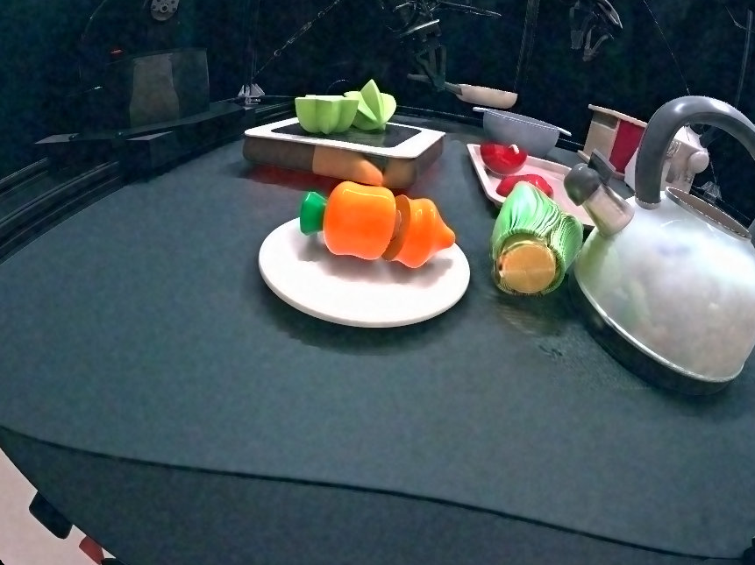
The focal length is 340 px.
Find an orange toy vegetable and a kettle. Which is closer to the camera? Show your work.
Orange toy vegetable: pixel (358, 219), depth ~ 14.7 cm
Kettle: pixel (688, 313), depth ~ 9.9 cm
Depths: 9.9 < 14.7
Closer: kettle
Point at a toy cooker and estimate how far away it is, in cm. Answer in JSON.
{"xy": [266, 145], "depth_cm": 25.2}
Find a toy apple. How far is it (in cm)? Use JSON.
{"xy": [493, 158], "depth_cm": 32.5}
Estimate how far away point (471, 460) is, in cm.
8.6
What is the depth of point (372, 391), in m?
0.106
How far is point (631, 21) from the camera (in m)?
0.482
